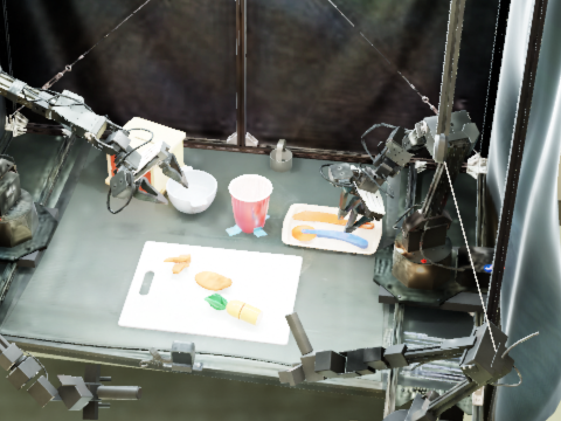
The toy pizza cutter at (303, 233) lies at roughly 279 cm from the camera.
Along the camera's viewing axis, the red party cup at (250, 213) is 275 cm out.
The beige tray at (365, 234) appears at a camera distance of 280 cm.
Out of pixel (32, 91) and pixel (402, 206), the one further from the camera is pixel (402, 206).
The distance separating the beige tray at (365, 234) and the toy pizza cutter at (303, 233) is roughly 14 cm.
